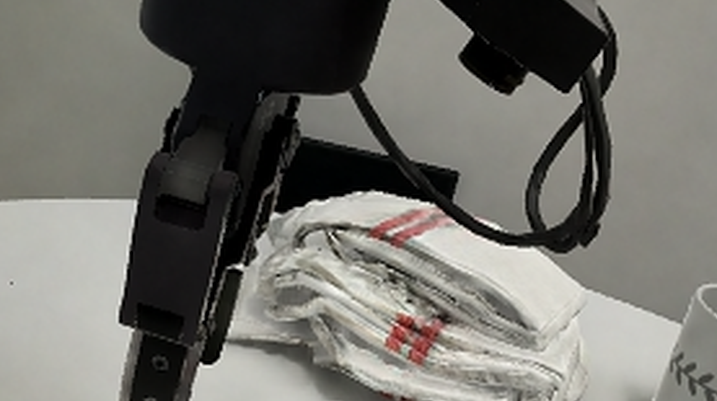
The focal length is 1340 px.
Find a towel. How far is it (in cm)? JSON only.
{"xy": [495, 298], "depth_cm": 78.0}
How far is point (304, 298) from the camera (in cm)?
80.8
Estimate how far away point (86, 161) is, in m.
1.193
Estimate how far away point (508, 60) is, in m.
0.382
